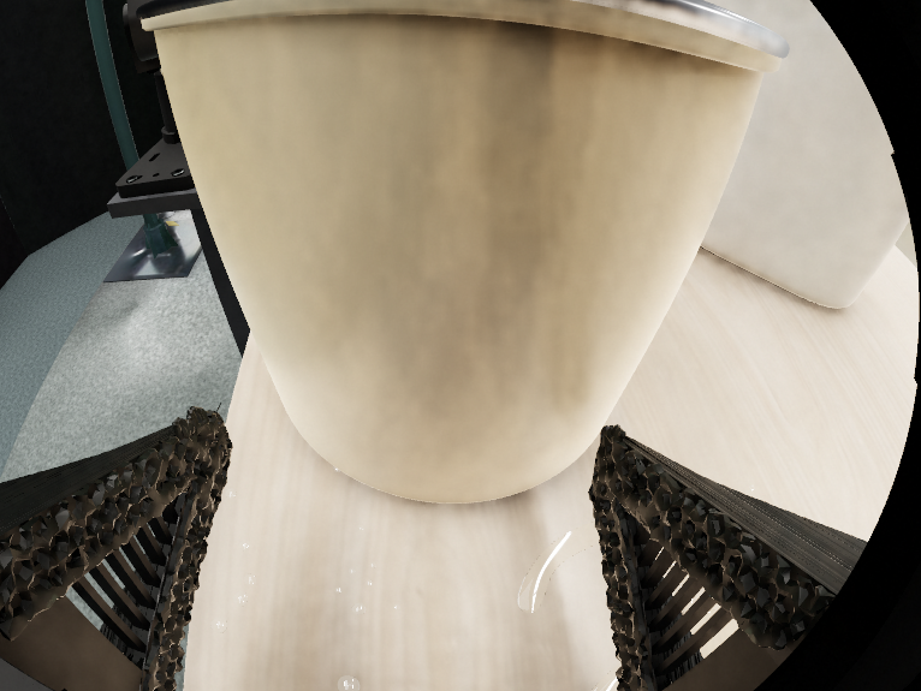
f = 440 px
Query: Which is closest to the gripper fingers — pixel (869, 337) or pixel (664, 373)?
Result: Pixel (664, 373) is nearer.
Query: I want to touch pixel (825, 412). How should I move, in my own frame?
Result: To get to pixel (825, 412): 194mm to the right, 34mm down and 36mm forward.
